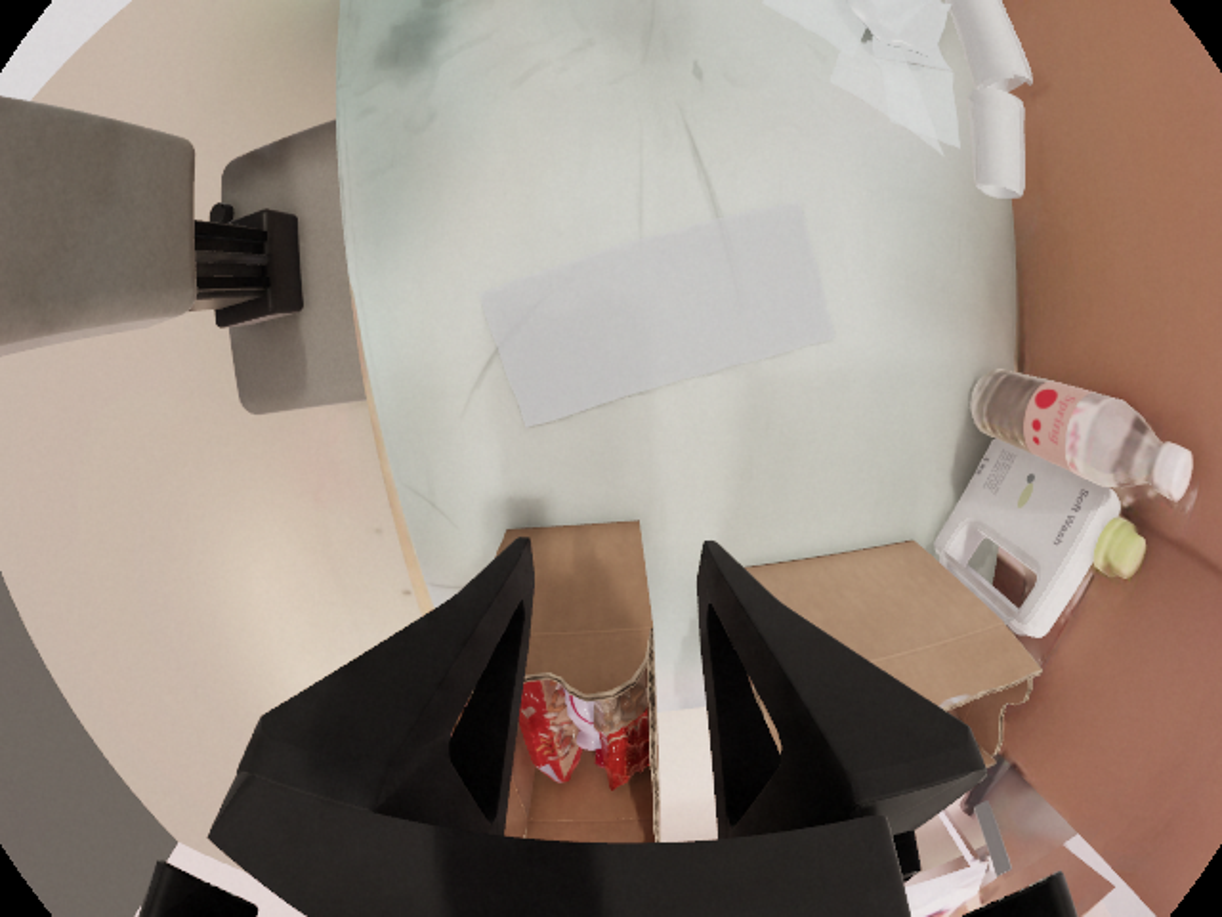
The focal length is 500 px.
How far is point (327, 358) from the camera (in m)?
0.669
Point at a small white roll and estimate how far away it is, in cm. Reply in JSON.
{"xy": [995, 161], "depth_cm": 26.6}
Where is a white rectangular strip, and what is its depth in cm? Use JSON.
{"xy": [726, 277], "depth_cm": 33.6}
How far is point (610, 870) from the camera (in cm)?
3.3
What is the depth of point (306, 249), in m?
0.617
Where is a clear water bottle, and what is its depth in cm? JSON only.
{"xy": [999, 407], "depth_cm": 32.0}
